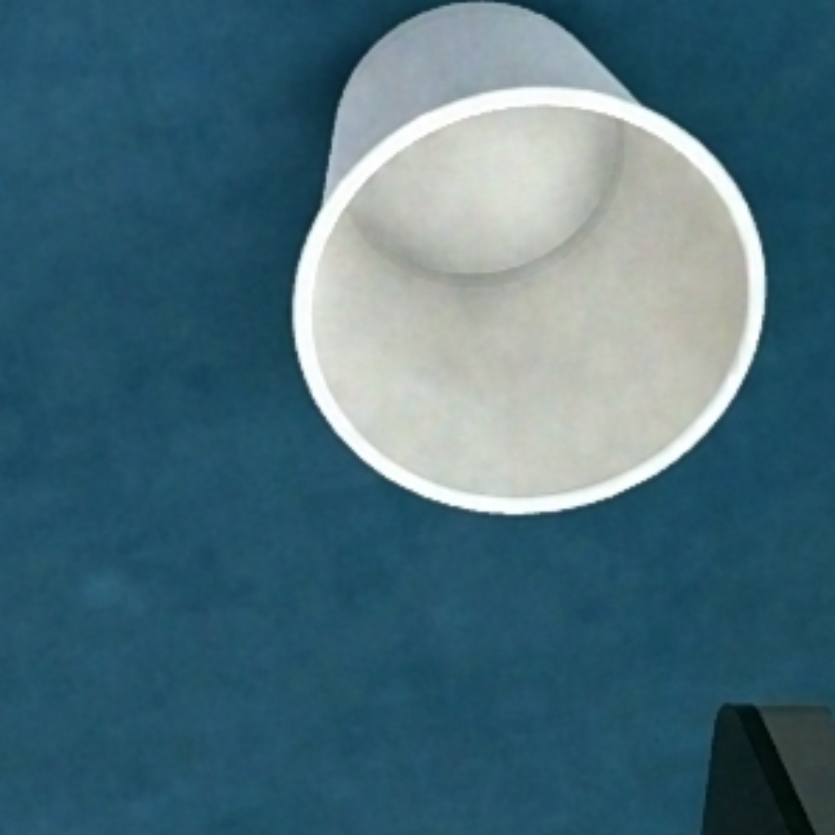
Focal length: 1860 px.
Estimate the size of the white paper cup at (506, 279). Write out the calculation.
Actual span ≈ 7.8 cm
Opposite edges: (334, 136), (696, 438)
Span in the image = sqrt((696 - 334)^2 + (438 - 136)^2) = 471 px
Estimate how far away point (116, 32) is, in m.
0.36
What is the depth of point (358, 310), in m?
0.34
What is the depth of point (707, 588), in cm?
40.9
